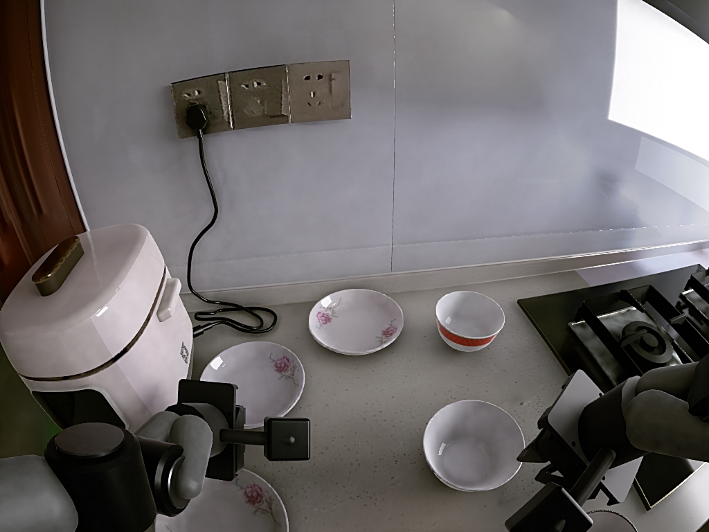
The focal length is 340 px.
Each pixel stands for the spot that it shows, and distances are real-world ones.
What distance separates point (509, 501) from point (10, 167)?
890 mm

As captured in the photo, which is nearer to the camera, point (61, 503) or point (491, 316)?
point (61, 503)

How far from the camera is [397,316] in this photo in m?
0.551

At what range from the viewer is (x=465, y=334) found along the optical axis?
522mm

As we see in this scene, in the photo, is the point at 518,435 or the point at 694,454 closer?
the point at 694,454

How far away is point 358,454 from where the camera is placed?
37.0 cm

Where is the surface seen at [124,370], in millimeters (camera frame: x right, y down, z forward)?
(-244, 112, 296)

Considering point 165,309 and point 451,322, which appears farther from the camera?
point 451,322

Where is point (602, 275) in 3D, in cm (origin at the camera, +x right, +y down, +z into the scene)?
(57.7, 2.2, 65.3)

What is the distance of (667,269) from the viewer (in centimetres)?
65.7

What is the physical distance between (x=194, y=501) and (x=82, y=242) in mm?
366

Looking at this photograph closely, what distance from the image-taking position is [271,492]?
0.997 feet

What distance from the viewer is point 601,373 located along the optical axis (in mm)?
423

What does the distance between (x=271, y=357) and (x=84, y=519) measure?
0.384 metres

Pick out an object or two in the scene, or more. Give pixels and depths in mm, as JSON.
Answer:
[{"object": "black power cord", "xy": [193, 113], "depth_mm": 403}, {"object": "black kitchen equipment", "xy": [613, 347], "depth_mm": 407}, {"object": "white bowl", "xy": [482, 452], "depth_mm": 348}, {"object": "white flower plate", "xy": [356, 334], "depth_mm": 536}]

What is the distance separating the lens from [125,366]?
29.7 cm

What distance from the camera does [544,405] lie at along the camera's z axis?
0.403 meters

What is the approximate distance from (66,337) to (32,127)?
411 millimetres
